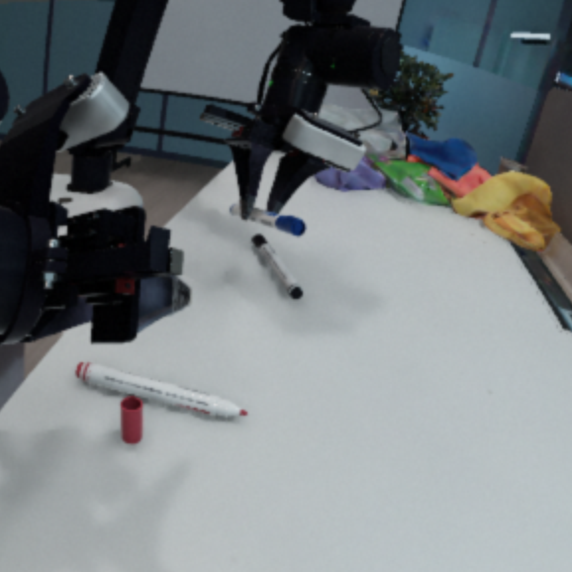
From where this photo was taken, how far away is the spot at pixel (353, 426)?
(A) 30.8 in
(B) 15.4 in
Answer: B
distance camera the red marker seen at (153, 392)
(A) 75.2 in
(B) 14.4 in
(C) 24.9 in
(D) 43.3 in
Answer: B
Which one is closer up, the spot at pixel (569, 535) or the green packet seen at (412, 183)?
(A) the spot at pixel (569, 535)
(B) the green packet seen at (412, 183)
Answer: A
